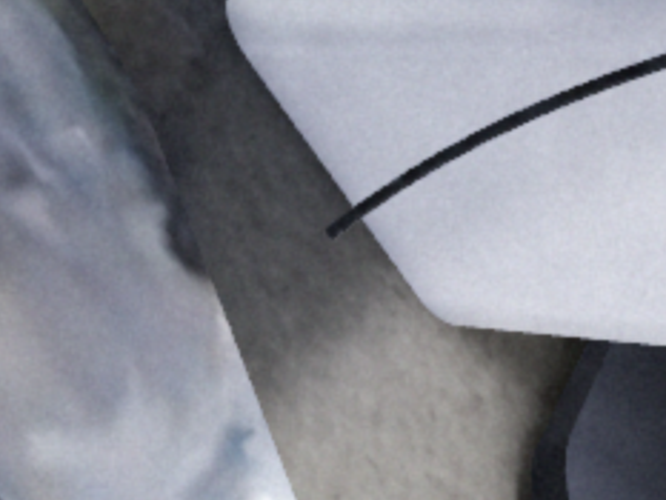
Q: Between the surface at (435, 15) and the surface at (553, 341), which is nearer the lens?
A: The surface at (435, 15)
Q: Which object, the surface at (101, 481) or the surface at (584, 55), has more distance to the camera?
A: The surface at (584, 55)
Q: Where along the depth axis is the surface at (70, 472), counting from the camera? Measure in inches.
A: 13.4 inches
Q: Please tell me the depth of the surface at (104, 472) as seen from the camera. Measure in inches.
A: 13.8 inches
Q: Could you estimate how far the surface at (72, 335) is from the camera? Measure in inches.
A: 14.4 inches
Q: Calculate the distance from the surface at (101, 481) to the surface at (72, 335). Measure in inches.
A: 2.0 inches
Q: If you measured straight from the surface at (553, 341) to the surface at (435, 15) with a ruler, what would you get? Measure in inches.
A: 10.4 inches
